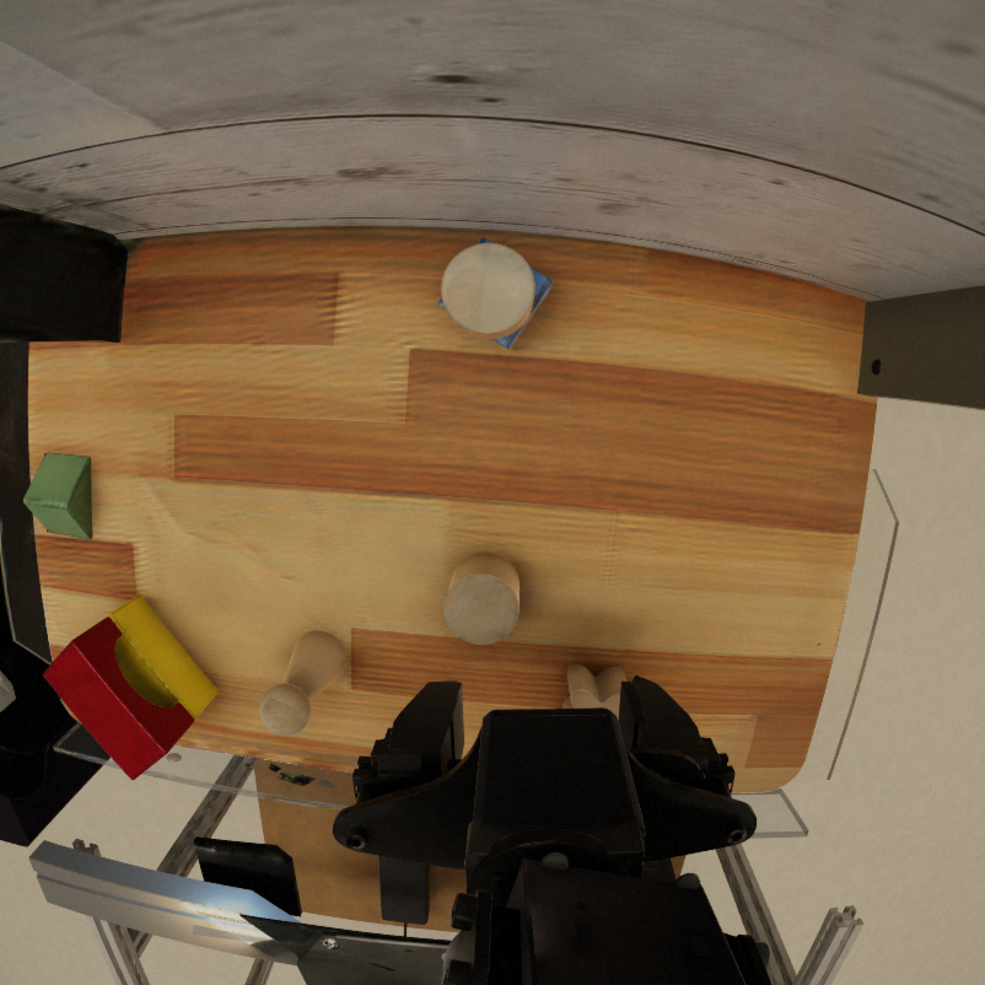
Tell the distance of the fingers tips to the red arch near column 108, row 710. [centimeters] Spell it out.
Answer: Eighteen centimetres
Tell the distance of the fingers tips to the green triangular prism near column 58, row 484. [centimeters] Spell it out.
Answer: Twenty-four centimetres
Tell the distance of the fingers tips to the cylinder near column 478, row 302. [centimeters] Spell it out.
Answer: Thirteen centimetres
